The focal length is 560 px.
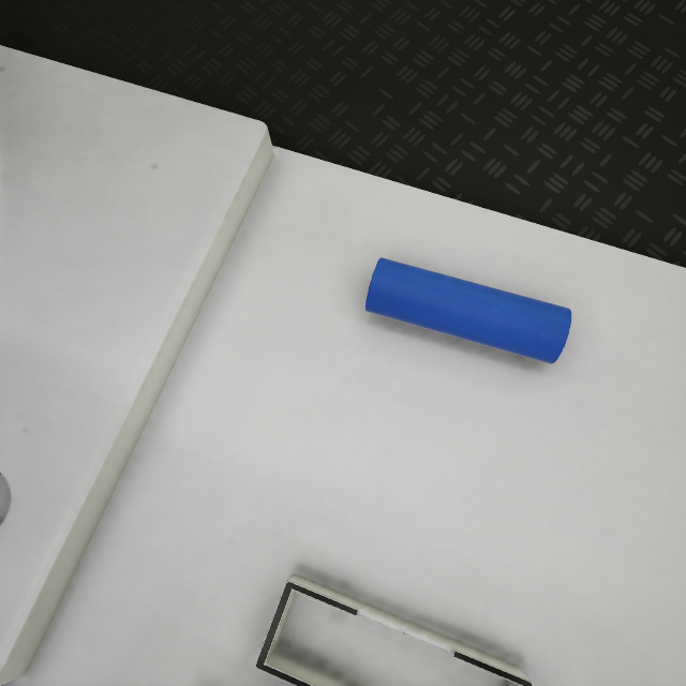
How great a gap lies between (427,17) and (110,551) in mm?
191

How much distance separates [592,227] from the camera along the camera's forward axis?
0.165m

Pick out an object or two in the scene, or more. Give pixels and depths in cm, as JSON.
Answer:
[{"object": "thin blue cylinder", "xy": [421, 304], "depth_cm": 13.9}]

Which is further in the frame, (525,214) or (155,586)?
(525,214)

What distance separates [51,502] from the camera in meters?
0.128

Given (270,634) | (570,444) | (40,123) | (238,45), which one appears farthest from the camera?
(238,45)

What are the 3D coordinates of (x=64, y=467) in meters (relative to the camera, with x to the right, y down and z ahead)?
(-0.064, 0.029, 0.130)

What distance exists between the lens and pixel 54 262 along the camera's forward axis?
0.146 metres

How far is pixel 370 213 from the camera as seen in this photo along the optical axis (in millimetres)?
162

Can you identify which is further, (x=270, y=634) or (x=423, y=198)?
(x=423, y=198)

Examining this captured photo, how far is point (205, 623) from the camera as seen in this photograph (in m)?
0.131

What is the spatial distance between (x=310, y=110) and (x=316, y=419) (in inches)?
4.02

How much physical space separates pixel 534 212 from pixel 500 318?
4.9cm

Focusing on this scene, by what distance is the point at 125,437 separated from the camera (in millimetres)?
136

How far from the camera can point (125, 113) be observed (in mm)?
160

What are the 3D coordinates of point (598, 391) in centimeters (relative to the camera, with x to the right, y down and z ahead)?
(6.6, 1.3, 14.4)

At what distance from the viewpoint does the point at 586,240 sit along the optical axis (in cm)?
15.7

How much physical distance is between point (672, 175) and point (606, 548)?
0.368 ft
